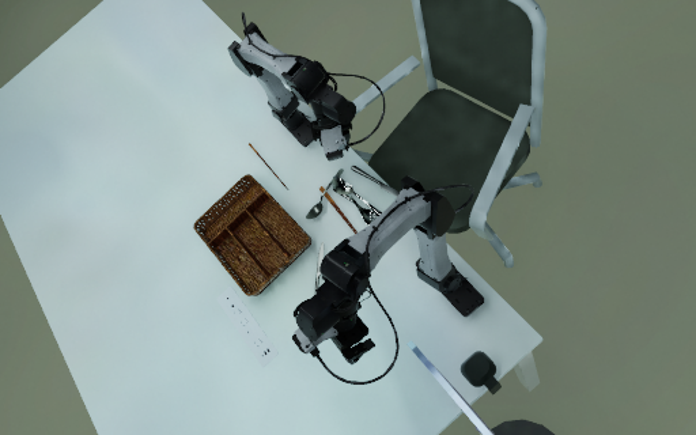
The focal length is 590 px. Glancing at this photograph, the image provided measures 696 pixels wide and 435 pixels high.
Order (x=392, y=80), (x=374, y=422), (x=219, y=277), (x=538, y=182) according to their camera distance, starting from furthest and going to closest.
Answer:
(x=538, y=182) > (x=392, y=80) > (x=219, y=277) > (x=374, y=422)

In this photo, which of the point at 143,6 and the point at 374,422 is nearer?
the point at 374,422

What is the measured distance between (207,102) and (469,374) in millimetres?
1301

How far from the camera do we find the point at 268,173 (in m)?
1.881

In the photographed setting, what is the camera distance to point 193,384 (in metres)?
1.668

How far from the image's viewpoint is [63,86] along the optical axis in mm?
2393

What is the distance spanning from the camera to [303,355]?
1.595 metres

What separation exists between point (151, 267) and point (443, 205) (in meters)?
1.108

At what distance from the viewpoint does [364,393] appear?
1501 mm

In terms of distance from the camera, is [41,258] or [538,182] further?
[538,182]

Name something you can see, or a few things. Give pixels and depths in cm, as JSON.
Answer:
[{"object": "silver utensil", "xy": [340, 189], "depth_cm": 175.6}, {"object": "brown wicker cutlery tray", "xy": [250, 252], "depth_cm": 177.7}]

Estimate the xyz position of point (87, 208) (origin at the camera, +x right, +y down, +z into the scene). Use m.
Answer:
(-0.910, -0.031, 2.075)

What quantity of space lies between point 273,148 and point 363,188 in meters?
0.357

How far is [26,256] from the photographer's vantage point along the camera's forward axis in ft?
6.819

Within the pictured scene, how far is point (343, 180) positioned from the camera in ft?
5.800

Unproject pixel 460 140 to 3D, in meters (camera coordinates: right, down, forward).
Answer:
(0.383, -0.262, 2.026)

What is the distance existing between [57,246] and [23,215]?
0.242 meters

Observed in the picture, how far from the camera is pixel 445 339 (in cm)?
149.1
